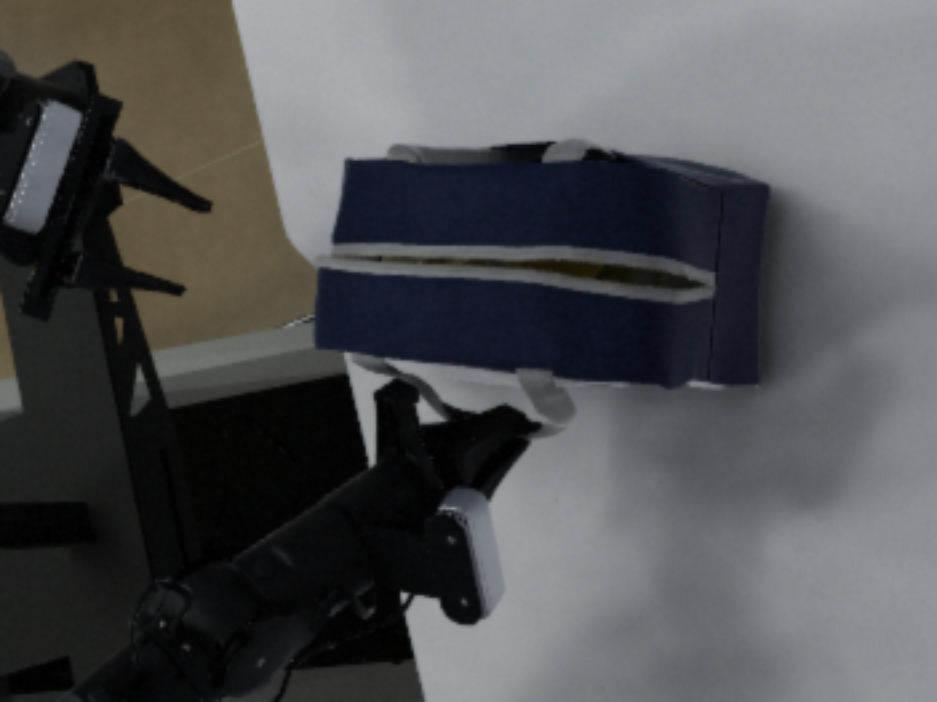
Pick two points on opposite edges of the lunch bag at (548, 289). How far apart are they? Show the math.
Actual span ≈ 26.9 cm
Edges: (317, 276), (760, 301)
Span in pixels = √((760 - 317)² + (301 - 276)²) = 444 px
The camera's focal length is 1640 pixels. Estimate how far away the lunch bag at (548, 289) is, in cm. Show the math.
Distance from the camera = focal length × actual span / span in pixels = 1640 × 26.9 / 444 = 99.4 cm
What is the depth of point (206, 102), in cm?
223.1
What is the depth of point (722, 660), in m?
1.02
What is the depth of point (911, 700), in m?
0.96
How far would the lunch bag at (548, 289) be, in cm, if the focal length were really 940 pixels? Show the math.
Distance from the camera = focal length × actual span / span in pixels = 940 × 26.9 / 444 = 57.0 cm
